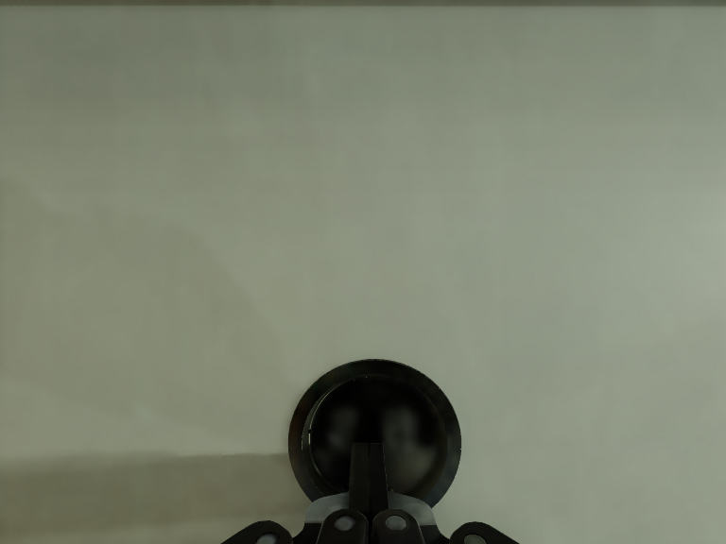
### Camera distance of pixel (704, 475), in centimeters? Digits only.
13.6

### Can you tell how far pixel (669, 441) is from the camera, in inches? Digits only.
5.3

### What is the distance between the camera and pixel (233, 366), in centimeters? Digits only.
13.7

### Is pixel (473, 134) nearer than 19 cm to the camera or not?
yes

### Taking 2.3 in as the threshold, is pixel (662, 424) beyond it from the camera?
yes

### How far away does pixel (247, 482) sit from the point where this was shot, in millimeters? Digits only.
139

